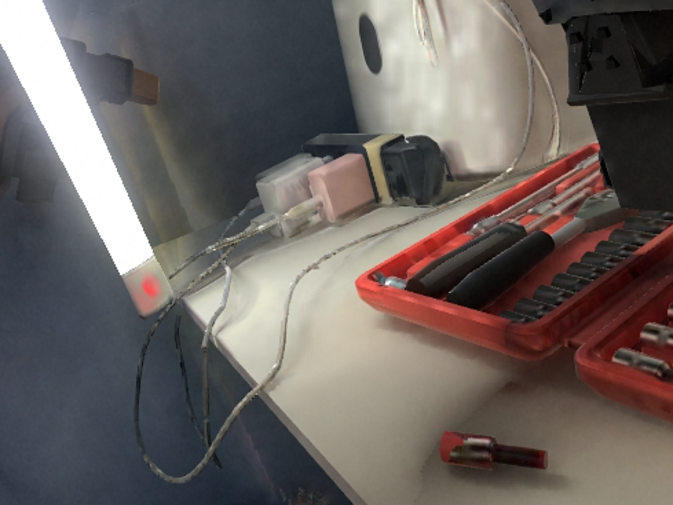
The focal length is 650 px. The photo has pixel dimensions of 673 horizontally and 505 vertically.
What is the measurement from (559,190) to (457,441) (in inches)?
9.62

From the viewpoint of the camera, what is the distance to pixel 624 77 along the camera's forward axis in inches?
7.55

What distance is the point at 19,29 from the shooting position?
377 mm

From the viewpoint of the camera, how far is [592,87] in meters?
0.202

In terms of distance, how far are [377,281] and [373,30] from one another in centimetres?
27.5

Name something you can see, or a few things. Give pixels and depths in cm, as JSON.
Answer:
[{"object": "ratchet wrench", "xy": [531, 252], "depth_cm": 33.3}]

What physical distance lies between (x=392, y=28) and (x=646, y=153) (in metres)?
0.348

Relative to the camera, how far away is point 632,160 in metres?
0.217

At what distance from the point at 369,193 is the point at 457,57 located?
12.9 centimetres

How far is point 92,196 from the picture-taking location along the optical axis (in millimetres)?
414

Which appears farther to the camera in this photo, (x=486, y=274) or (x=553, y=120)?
(x=553, y=120)

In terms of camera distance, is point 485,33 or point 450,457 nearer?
point 450,457

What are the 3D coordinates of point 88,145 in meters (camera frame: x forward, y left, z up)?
(0.417, 0.164, 0.071)

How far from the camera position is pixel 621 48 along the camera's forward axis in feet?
0.613

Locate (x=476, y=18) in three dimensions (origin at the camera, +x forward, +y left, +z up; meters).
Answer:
(0.476, -0.101, 0.170)

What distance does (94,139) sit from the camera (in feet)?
1.390

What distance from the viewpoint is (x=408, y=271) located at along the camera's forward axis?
36.8 cm
